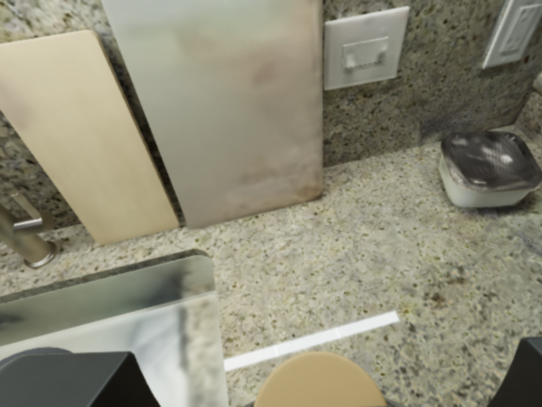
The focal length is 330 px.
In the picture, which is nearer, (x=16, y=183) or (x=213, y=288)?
(x=16, y=183)

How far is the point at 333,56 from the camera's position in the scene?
0.45m

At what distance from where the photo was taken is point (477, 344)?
402 millimetres

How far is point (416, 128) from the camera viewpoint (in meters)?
0.60

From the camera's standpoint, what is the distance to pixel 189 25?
37.3cm

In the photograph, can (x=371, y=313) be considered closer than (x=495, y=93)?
Yes

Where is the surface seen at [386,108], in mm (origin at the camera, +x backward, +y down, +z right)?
(-548, -161, 198)

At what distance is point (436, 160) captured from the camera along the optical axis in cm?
60.6

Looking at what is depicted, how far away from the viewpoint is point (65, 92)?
407mm

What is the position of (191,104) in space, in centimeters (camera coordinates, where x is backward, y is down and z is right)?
(-42.9, -12.7, -10.1)

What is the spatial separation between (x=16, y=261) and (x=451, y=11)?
771 millimetres

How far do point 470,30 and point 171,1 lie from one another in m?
0.42

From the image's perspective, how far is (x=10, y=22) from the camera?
14.30 inches

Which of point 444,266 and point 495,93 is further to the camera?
point 495,93

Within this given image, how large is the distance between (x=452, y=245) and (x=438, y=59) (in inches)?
11.40

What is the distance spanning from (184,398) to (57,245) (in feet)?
1.09

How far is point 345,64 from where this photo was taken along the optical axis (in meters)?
0.46
